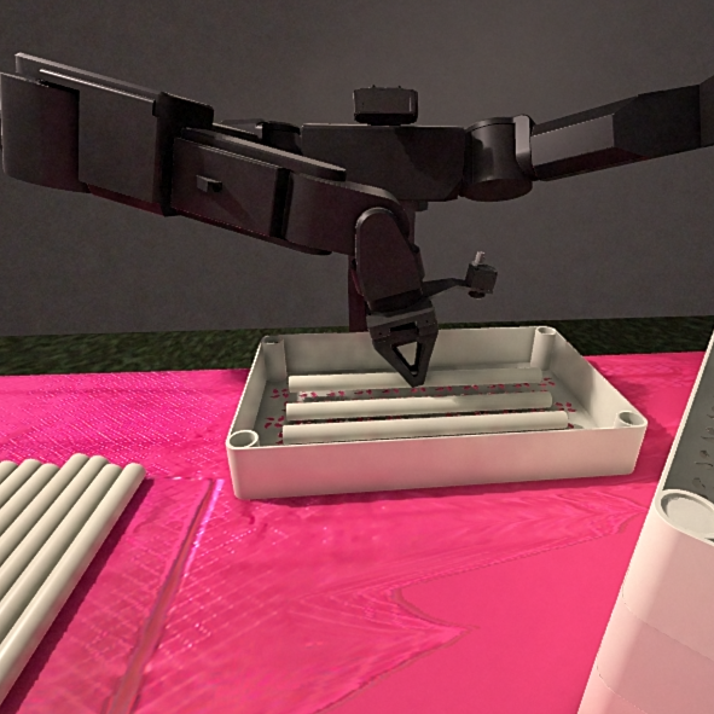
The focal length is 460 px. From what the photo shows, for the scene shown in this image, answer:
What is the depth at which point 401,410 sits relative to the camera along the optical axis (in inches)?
19.05

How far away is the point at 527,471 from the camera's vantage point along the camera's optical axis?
15.64 inches

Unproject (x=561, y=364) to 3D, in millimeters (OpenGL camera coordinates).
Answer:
(249, -8, -543)

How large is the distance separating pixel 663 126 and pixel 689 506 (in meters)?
0.662

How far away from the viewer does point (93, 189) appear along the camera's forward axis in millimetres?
448

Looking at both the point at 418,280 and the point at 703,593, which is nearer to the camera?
the point at 703,593

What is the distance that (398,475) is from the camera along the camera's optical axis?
15.47 inches

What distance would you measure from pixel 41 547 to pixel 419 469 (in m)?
0.279

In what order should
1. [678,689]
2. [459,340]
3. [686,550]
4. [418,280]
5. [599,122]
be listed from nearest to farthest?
[686,550]
[678,689]
[418,280]
[459,340]
[599,122]

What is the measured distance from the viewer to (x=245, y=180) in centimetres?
40.9

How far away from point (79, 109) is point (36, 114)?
0.108 feet

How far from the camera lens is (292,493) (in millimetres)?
397

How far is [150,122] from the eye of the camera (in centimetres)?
40.0

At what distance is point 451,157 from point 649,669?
2.326 ft

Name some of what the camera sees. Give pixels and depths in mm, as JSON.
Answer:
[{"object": "white plastic tube", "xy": [326, 382], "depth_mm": 507}]

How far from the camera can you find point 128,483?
0.400 metres

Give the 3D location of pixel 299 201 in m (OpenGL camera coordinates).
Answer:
(-0.049, 0.136, -0.404)
